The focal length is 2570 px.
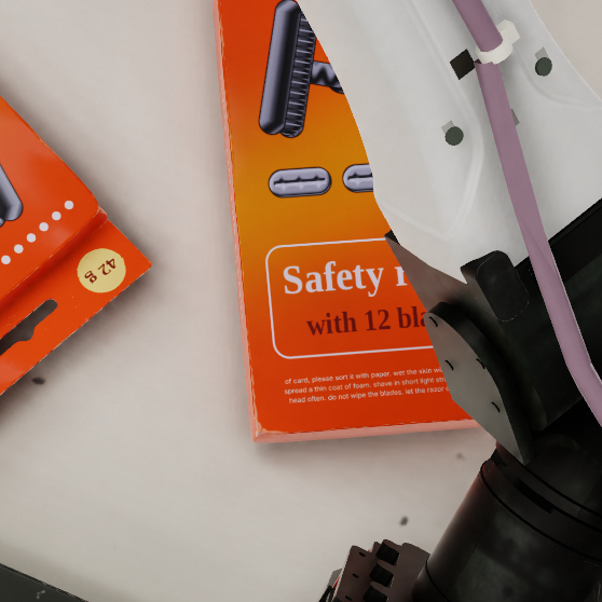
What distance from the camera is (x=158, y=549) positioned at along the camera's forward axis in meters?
0.907

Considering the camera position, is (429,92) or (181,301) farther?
(181,301)

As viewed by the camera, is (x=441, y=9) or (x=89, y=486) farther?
(x=89, y=486)

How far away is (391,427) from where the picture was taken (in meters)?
0.904

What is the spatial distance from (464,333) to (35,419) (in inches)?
9.12

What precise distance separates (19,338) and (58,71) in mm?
100

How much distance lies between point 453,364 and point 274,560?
17.8 centimetres

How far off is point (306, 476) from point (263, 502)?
0.71 inches

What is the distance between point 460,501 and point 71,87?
0.206 metres

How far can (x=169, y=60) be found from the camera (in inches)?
37.08

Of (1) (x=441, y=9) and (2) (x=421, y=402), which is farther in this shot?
(2) (x=421, y=402)

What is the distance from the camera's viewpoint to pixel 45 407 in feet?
2.994

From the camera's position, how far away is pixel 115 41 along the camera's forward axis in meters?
0.941

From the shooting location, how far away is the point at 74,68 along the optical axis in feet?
3.076

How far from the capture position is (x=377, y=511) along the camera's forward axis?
917 mm

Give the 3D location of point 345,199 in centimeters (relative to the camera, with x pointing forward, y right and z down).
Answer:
(91.2, 1.6, -3.6)

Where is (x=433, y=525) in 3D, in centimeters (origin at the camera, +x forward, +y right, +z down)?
(91.8, 4.7, 8.0)

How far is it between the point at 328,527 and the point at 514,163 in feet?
0.855

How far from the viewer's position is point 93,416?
2.997ft

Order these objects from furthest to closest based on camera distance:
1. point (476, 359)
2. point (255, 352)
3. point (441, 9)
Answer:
1. point (255, 352)
2. point (476, 359)
3. point (441, 9)

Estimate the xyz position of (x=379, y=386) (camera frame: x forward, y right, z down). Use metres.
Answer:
(0.901, 0.027, 0.030)

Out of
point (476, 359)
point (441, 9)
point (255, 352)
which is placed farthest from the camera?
point (255, 352)

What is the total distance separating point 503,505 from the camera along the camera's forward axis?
2.605 feet
